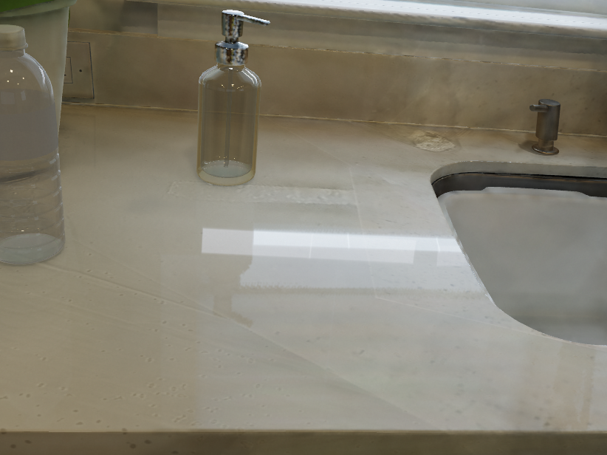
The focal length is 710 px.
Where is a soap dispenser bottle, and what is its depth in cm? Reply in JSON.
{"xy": [236, 86], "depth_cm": 76.0}
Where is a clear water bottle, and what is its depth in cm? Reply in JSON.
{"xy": [31, 226], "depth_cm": 60.5}
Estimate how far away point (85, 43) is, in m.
0.96
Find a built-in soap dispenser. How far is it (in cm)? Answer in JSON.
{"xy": [549, 119], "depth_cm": 99.5}
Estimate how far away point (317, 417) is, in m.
0.49
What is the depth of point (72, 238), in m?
0.67
